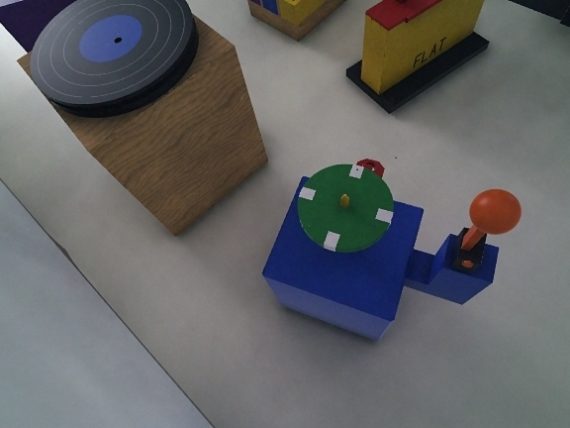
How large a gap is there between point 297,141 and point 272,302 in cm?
21.7

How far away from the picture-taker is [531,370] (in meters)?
0.36

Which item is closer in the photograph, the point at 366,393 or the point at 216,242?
the point at 366,393

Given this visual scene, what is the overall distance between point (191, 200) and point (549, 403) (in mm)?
410

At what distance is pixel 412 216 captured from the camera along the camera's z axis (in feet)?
1.05

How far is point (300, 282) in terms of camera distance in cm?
30.8

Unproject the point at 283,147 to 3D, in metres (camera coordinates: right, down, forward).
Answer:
(-0.002, -0.089, 0.511)

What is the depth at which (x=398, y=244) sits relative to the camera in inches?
12.27

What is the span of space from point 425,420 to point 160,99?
1.231 feet

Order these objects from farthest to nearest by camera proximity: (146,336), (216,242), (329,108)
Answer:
(329,108) > (216,242) > (146,336)

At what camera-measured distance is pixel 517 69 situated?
0.52 meters

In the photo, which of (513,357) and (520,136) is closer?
(513,357)

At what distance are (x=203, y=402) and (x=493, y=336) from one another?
29.9cm

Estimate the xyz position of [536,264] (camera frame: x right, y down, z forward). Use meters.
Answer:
(0.266, 0.053, 0.406)

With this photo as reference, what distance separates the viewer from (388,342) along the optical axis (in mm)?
391

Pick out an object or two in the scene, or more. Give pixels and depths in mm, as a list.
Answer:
- yellow slotted box (408, 37): 454 mm
- record (82, 33): 344 mm
- wooden box (182, 151): 380 mm
- blue box machine (332, 263): 312 mm

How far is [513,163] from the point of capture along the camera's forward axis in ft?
1.50

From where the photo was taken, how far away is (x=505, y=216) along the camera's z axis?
18.9 centimetres
